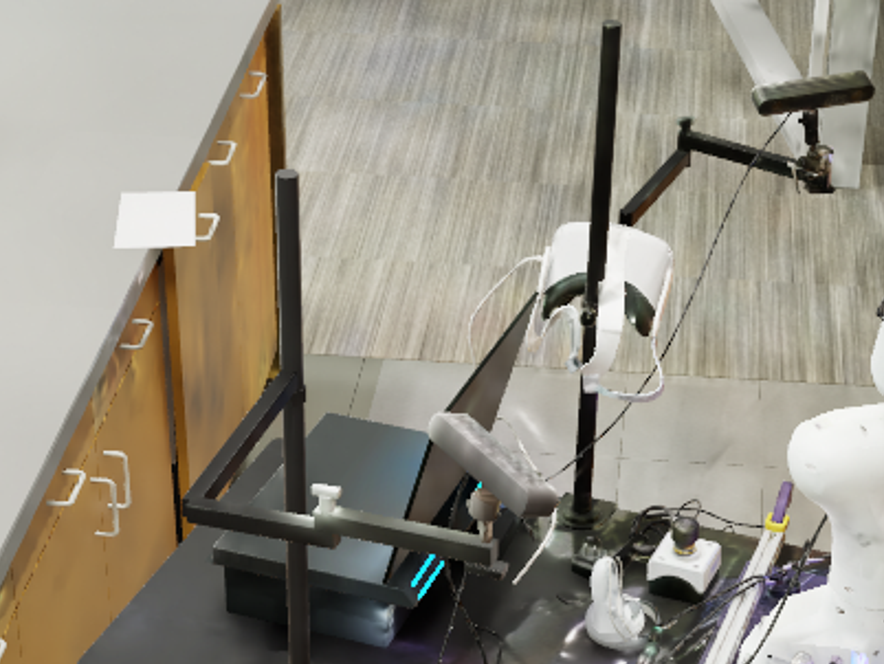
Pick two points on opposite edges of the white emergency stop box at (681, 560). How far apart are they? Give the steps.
Physical size ~ 9.0 cm
Opposite edges: (657, 548), (716, 578)
Size in pixels = sqrt((716 - 657)**2 + (578 - 548)**2) = 66 px
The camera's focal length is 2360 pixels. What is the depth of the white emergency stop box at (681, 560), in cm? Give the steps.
Distance = focal length * physical size / size in pixels = 2360 * 9.0 / 66 = 321.8 cm
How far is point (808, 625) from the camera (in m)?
2.884
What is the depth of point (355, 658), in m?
3.000
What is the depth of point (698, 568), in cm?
309.2
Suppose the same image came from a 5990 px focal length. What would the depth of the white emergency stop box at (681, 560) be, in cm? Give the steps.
Distance = focal length * physical size / size in pixels = 5990 * 9.0 / 66 = 816.8 cm
